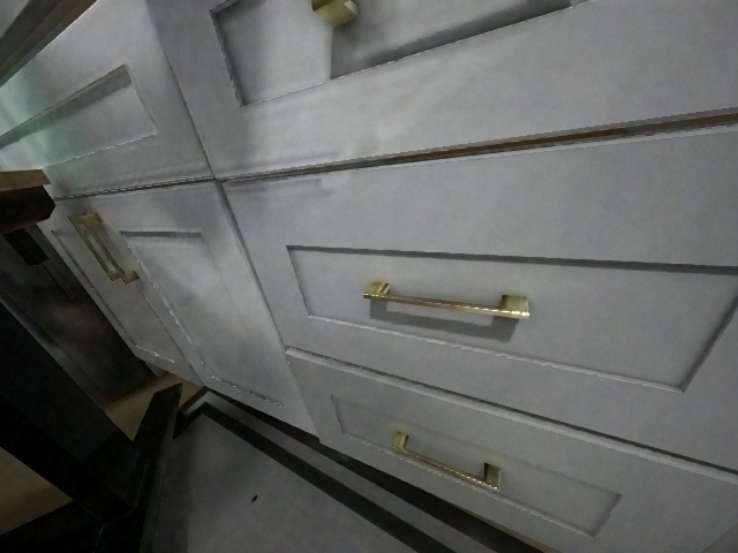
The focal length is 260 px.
nearest pick (the point at (511, 228), the cabinet door at pixel (190, 294))	The point at (511, 228).
nearest pick (the point at (326, 125), the point at (143, 250))	The point at (326, 125).
nearest pick (the point at (498, 318), the point at (318, 88))	The point at (318, 88).
nearest pick (the point at (648, 145), the point at (722, 464))	The point at (648, 145).
